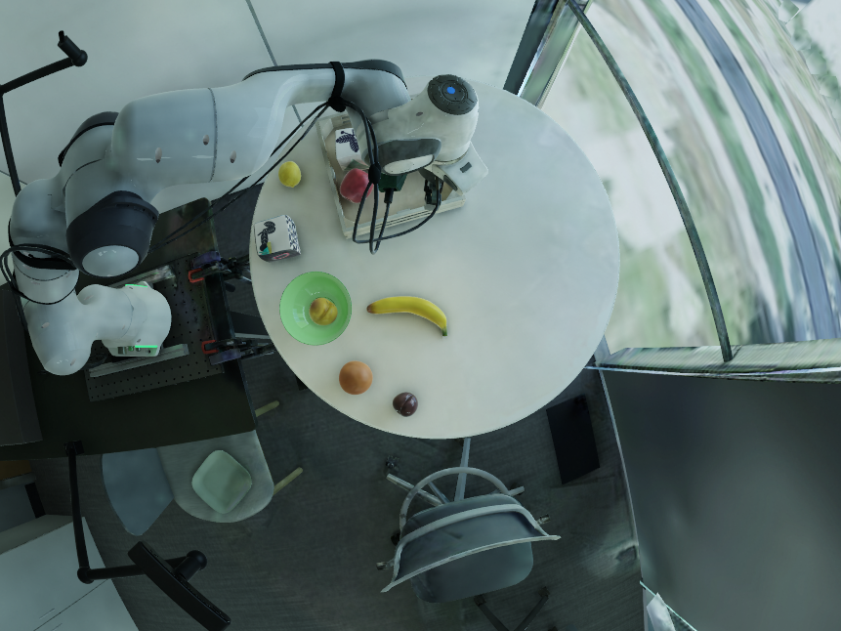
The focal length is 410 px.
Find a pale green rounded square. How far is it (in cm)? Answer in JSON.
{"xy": [221, 486], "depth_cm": 135.5}
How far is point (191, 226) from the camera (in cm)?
95.2
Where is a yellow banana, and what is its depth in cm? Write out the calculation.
Pixel: (424, 311)
Edge pixels: (378, 300), (446, 321)
Span in the image = sqrt((446 - 378)^2 + (321 - 300)^2) = 71 px
Actual span: about 15.3 cm
Distance = focal length * actual span / span in the image = 410 * 15.3 / 71 = 88.4 cm
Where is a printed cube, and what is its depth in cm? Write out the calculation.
Pixel: (274, 231)
Edge pixels: (255, 243), (296, 234)
Span in the image = sqrt((296 - 255)^2 + (243 - 234)^2) = 42 px
Actual span: about 9.4 cm
Distance = focal length * actual span / span in the image = 410 * 9.4 / 42 = 91.8 cm
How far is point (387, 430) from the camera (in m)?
0.84
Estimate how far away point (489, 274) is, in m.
0.91
